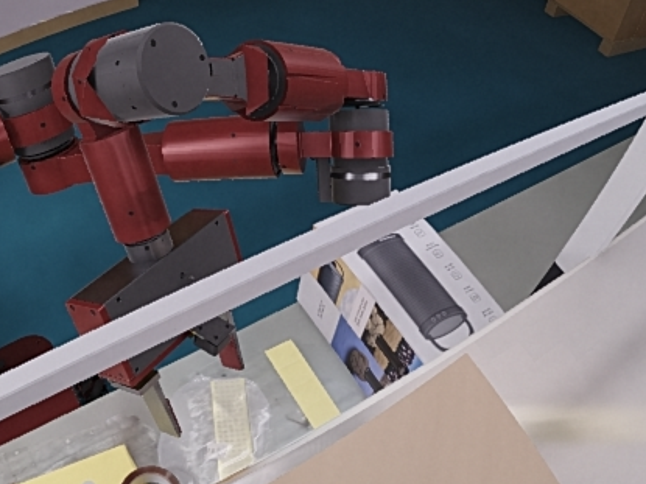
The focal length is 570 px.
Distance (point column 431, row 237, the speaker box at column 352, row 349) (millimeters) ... 250
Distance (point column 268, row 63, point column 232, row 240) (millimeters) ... 158
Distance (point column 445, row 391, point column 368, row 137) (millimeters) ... 300
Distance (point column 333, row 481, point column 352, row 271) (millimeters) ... 614
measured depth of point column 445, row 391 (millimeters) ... 367
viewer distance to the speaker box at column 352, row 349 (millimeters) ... 1031
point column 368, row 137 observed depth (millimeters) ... 584
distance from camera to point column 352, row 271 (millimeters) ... 923
